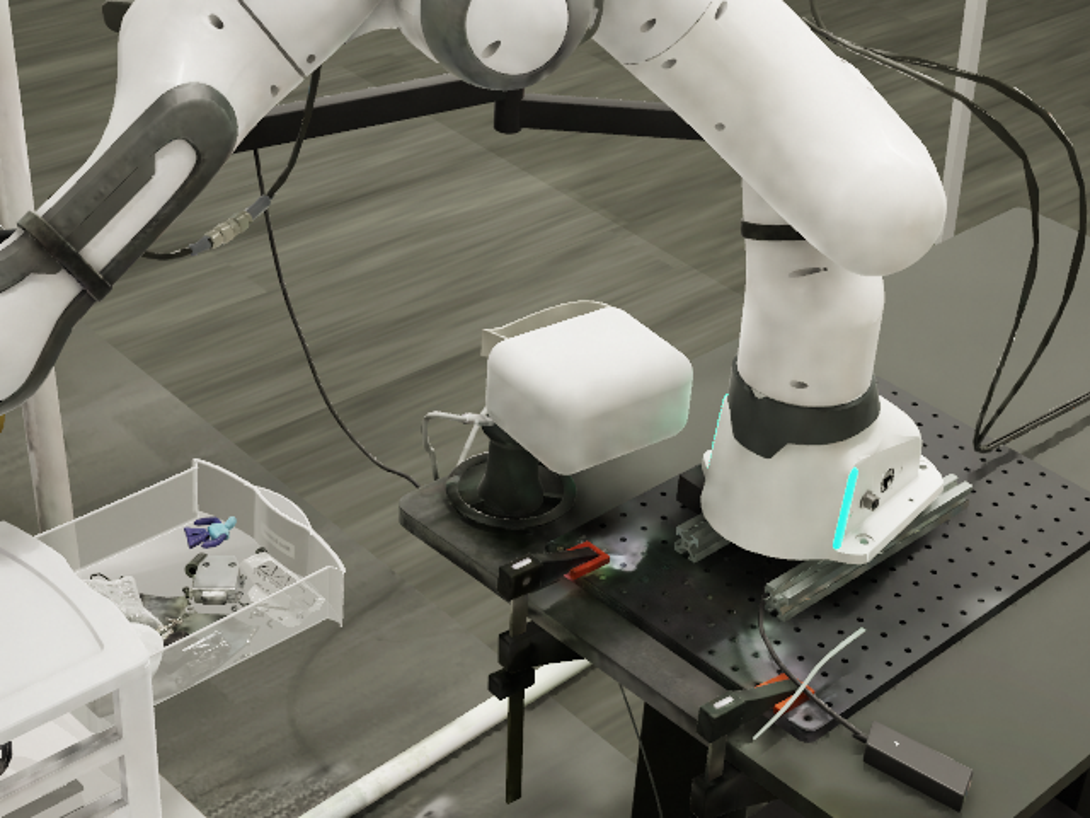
[request] narrower than 0.062 feet, the grey angular block?
[A] No
[B] Yes
[reply] [A] No
